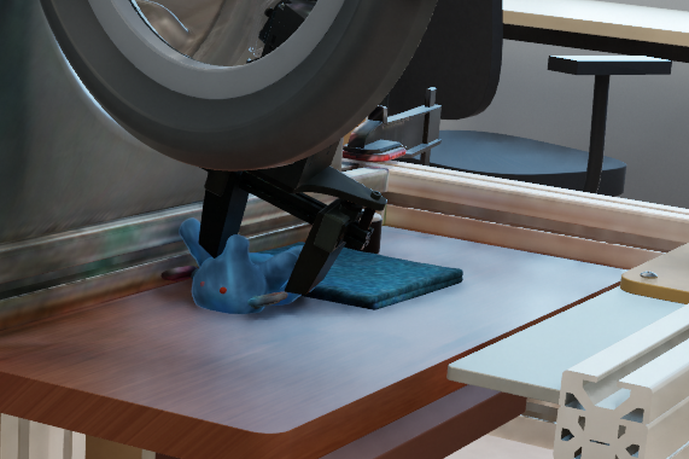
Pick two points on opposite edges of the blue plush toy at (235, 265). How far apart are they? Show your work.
Actual size ≈ 4.1 cm
Edges: (224, 312), (243, 235)
Apparent size = √((243 - 224)² + (312 - 235)²) = 79 px
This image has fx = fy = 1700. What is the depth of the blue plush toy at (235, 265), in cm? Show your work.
Distance = focal length × actual size / apparent size = 1700 × 4.1 / 79 = 88.2 cm
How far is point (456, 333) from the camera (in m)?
0.864
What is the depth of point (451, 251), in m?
1.063
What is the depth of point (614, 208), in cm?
105.1
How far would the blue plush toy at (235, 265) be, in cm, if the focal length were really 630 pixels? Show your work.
Distance = focal length × actual size / apparent size = 630 × 4.1 / 79 = 32.7 cm
